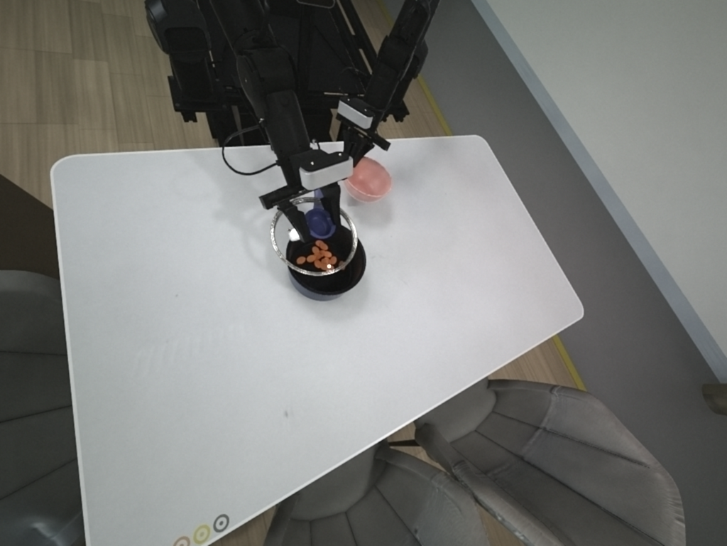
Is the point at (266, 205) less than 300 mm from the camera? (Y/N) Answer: N.
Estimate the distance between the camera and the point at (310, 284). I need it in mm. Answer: 562 mm.
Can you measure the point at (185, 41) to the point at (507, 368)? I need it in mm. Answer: 1961 mm.
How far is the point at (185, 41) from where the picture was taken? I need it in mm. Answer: 513 mm.
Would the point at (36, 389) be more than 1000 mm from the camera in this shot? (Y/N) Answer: N.
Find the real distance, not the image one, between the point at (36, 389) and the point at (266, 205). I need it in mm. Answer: 611 mm.
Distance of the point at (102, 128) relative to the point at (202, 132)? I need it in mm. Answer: 451 mm.
